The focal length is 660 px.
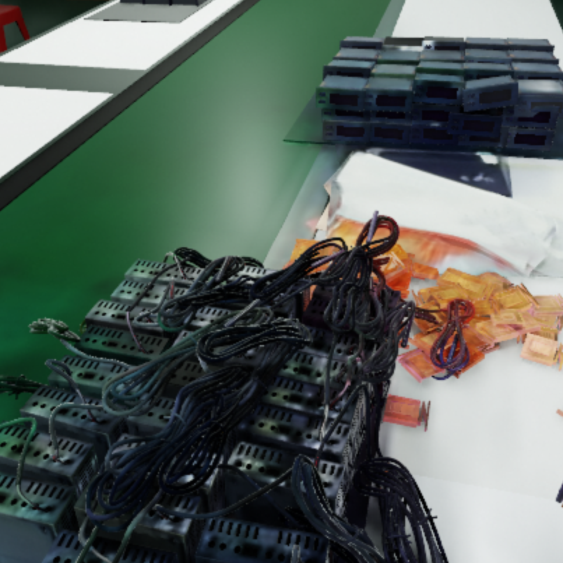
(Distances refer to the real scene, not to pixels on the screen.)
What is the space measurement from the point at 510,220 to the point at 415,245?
0.15m

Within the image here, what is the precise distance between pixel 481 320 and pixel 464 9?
4.653 ft

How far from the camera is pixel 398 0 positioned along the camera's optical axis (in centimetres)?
191.1

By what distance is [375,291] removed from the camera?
545mm

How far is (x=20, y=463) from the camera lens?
407mm

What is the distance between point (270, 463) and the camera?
1.387 ft

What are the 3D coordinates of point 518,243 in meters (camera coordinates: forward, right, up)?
(0.764, 0.271, 0.044)

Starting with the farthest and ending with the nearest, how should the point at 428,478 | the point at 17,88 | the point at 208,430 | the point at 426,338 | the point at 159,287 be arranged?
the point at 17,88
the point at 426,338
the point at 159,287
the point at 428,478
the point at 208,430

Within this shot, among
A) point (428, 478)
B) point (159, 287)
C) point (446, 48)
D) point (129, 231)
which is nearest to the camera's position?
point (428, 478)

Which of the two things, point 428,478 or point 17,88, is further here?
point 17,88

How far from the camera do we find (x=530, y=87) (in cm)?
99.9

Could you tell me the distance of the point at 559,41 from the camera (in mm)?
1521

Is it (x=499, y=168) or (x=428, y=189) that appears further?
(x=499, y=168)

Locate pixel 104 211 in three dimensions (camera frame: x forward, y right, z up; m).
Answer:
(0.878, -0.240, 0.095)

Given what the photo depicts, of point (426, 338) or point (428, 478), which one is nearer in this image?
point (428, 478)

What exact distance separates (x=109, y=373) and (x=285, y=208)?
444 mm

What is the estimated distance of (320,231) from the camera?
2.709 ft

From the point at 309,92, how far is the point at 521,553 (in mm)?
975

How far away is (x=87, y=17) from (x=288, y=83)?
2.670 ft

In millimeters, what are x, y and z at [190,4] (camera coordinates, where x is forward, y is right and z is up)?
(1884, -265, 808)

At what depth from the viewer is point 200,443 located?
0.40 m

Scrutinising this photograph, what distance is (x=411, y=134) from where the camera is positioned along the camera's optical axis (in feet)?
3.37

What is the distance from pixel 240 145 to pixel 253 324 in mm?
643
